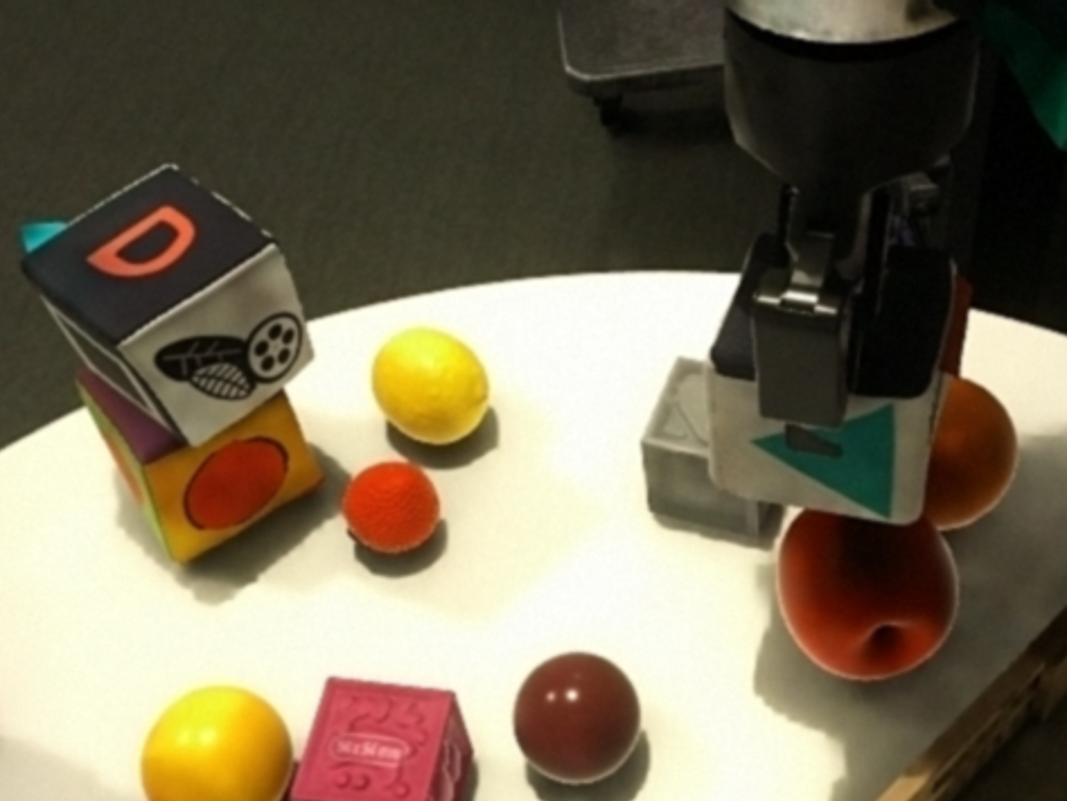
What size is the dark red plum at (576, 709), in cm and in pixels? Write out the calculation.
Real size ≈ 5.2 cm
Edges: (576, 652), (576, 782)
Apparent size = 782 - 652 = 130 px
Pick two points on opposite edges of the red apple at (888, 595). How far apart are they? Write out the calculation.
Real size ≈ 7.3 cm
Edges: (778, 591), (958, 598)
Apparent size = √((958 - 778)² + (598 - 591)²) = 180 px
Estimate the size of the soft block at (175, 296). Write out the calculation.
Real size ≈ 10.9 cm
Edges: (110, 198), (252, 410)
Apparent size = √((252 - 110)² + (410 - 198)²) = 255 px
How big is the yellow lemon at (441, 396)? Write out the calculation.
Real size ≈ 6.0 cm
Edges: (386, 341), (473, 428)
Apparent size = √((473 - 386)² + (428 - 341)²) = 123 px
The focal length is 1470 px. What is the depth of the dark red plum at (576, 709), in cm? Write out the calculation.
Depth = focal length · real size / apparent size = 1470 · 5.2 / 130 = 58.8 cm
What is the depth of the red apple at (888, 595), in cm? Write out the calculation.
Depth = focal length · real size / apparent size = 1470 · 7.3 / 180 = 59.6 cm
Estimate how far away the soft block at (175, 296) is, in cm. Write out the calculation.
Depth = focal length · real size / apparent size = 1470 · 10.9 / 255 = 62.8 cm
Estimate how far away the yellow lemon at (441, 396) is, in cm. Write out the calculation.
Depth = focal length · real size / apparent size = 1470 · 6.0 / 123 = 71.7 cm
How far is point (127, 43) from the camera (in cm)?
225.4
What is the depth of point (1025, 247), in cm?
107.9
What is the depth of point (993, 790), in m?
0.591
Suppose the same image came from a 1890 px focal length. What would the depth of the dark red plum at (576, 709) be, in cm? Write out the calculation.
Depth = focal length · real size / apparent size = 1890 · 5.2 / 130 = 75.6 cm
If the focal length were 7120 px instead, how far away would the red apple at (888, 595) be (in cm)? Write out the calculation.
Depth = focal length · real size / apparent size = 7120 · 7.3 / 180 = 288.8 cm
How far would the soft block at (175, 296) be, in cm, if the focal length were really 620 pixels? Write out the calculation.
Depth = focal length · real size / apparent size = 620 · 10.9 / 255 = 26.5 cm
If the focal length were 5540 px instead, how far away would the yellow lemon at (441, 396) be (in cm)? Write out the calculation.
Depth = focal length · real size / apparent size = 5540 · 6.0 / 123 = 270.2 cm
